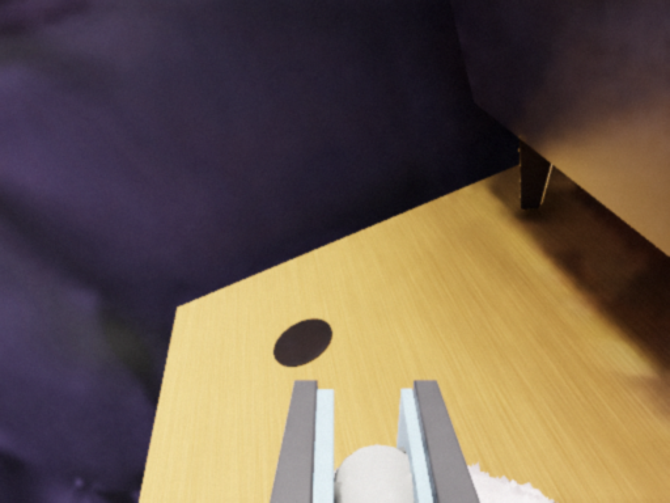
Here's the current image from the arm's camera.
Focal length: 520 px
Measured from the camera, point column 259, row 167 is 60.3 cm away.
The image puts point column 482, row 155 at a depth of 66.7 cm.
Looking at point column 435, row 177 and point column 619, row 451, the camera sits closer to point column 619, row 451.
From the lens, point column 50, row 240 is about 65.6 cm away.
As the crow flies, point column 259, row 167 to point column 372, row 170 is 13.8 cm.
